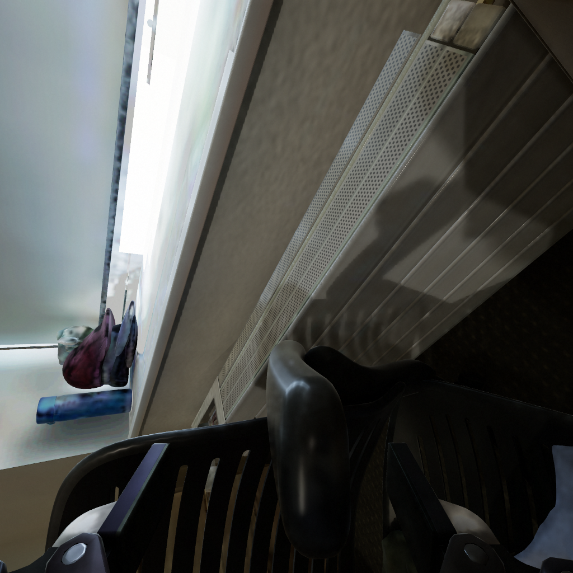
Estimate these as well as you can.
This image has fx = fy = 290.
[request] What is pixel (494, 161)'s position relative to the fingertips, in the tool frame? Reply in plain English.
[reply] Estimate: 24.4 cm to the right, 17.9 cm up and 24.0 cm forward.
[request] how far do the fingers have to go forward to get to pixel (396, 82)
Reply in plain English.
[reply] I'd say 23.8 cm.
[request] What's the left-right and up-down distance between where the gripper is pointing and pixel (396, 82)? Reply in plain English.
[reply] Shift 12.4 cm to the right and 26.1 cm up.
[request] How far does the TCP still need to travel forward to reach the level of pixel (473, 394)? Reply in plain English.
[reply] Around 20.3 cm forward.
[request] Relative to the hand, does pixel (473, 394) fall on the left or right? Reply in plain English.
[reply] That's right.
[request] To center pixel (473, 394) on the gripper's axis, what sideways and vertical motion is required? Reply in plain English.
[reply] The alignment correction needed for pixel (473, 394) in the end effector's frame is 22.4 cm to the right and 9.1 cm down.
